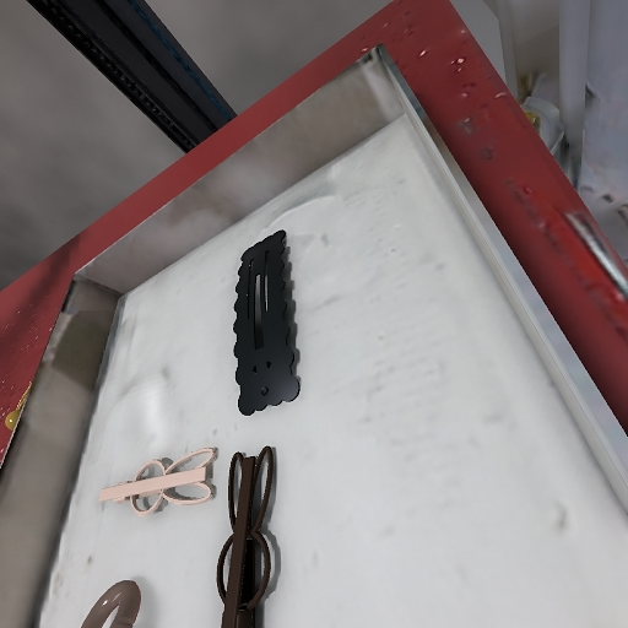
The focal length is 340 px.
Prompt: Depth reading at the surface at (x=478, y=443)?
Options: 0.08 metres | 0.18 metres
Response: 0.08 metres

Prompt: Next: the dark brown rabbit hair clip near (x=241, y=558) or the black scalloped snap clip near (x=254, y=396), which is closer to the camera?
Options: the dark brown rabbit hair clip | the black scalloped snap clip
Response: the dark brown rabbit hair clip

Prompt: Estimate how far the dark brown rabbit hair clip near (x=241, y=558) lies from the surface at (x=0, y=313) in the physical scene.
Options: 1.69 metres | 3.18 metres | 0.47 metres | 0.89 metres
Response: 0.47 metres

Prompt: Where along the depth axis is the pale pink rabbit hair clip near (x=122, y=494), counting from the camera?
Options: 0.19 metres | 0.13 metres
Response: 0.13 metres

